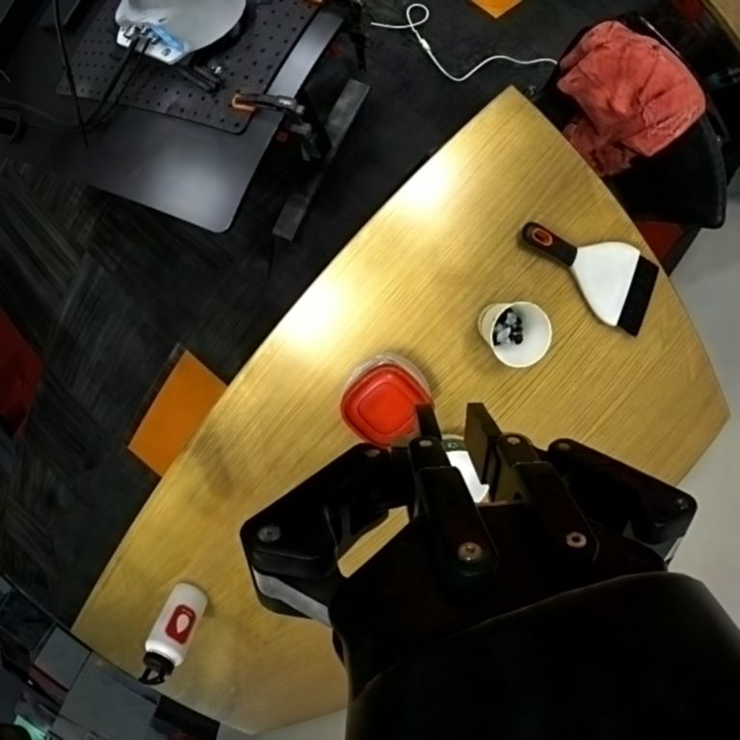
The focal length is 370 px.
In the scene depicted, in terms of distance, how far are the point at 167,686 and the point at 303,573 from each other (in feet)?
5.484

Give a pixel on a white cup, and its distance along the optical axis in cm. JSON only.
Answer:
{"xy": [537, 322], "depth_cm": 48.7}

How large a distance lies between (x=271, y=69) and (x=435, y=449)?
21.90 inches

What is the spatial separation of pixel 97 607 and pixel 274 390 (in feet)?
3.449

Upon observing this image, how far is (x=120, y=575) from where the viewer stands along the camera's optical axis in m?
0.741

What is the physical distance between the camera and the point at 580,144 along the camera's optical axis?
612 millimetres

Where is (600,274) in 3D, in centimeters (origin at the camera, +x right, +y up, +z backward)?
(38.3, 15.9, -52.2)

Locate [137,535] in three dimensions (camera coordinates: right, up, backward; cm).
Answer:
(-54.5, -38.7, -69.4)

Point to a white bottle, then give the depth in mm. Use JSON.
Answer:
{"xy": [171, 623], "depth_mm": 600}

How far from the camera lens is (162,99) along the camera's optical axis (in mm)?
402

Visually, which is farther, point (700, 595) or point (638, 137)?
point (638, 137)

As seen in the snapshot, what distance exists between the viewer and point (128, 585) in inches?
29.52

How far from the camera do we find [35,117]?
0.393m

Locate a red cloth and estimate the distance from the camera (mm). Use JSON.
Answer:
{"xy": [652, 109], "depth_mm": 422}

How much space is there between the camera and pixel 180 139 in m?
0.434

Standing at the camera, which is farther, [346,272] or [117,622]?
[117,622]

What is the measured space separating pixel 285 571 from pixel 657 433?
83.8 centimetres

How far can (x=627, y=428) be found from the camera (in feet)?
2.019

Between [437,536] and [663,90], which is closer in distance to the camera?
[437,536]

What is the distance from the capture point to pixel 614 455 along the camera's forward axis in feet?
2.070
